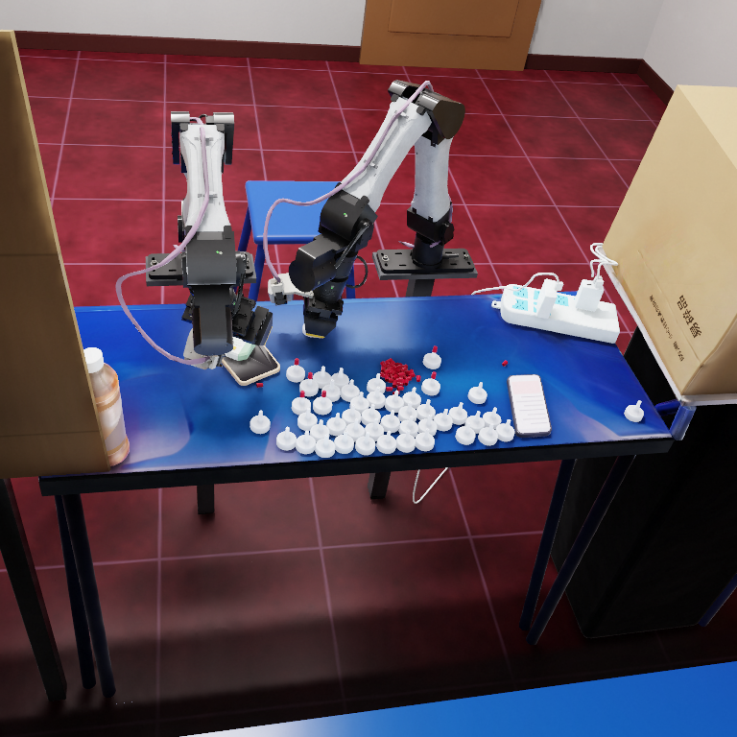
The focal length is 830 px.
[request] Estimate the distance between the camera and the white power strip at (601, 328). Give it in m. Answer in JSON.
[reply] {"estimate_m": 1.61}
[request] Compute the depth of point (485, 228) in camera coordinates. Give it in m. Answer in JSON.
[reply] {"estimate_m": 3.30}
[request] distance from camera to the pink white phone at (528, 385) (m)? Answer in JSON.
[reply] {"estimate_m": 1.50}
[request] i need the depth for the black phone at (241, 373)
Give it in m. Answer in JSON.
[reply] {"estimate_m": 1.43}
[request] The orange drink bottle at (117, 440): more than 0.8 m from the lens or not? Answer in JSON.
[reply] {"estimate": true}
